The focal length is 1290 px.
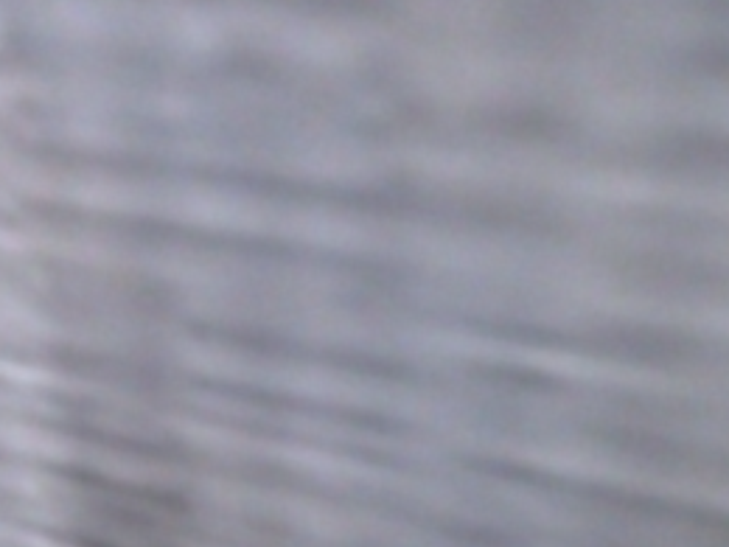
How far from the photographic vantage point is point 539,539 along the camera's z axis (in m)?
0.12

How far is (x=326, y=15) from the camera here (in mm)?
100

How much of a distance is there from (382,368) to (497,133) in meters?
0.03

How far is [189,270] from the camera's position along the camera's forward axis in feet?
0.38

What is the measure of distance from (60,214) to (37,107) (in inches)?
0.41

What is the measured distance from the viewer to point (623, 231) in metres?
0.10

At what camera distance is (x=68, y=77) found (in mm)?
112

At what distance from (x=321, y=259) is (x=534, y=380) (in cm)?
2.0

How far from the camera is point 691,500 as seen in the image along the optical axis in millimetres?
108

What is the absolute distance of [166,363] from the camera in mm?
123

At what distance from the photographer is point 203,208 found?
11.3 cm

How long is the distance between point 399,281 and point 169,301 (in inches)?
0.93

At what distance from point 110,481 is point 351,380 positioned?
0.03 meters

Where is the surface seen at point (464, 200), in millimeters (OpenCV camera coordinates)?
(8, -6, 103)

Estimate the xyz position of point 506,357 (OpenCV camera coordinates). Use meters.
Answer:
(0.011, 0.007, 0.108)

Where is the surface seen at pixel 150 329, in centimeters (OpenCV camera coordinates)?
(-2.1, 0.5, 12.2)

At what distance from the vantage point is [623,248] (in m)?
0.10
